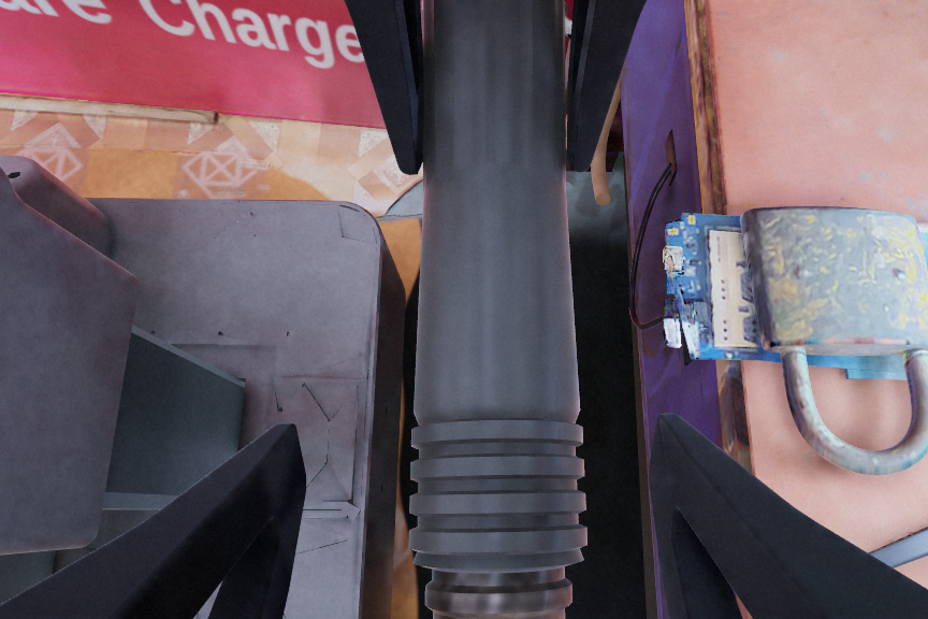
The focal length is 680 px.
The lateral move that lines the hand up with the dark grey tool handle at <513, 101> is 0.7 centimetres to the right.
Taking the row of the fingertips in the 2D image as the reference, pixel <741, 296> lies above it.
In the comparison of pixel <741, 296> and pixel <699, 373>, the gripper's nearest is pixel <741, 296>.
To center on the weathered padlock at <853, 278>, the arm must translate right.
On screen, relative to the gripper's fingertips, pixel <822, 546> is lower.
